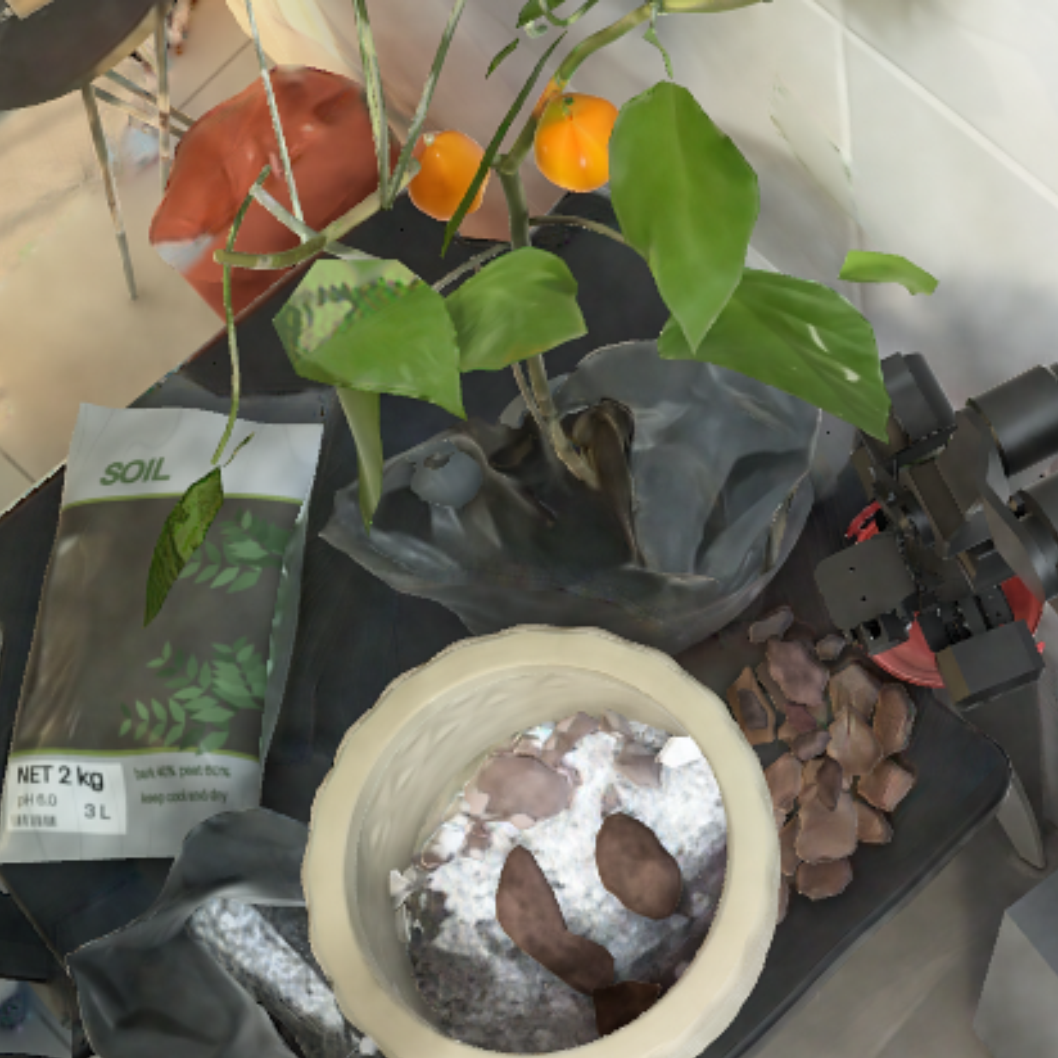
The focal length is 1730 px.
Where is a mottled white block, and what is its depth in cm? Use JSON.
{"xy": [283, 997], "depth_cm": 113.3}
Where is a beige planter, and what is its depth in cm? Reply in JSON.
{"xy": [394, 810], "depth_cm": 106.5}
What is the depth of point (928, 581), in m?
1.051
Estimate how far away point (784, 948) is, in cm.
118.3
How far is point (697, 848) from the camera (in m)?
1.087
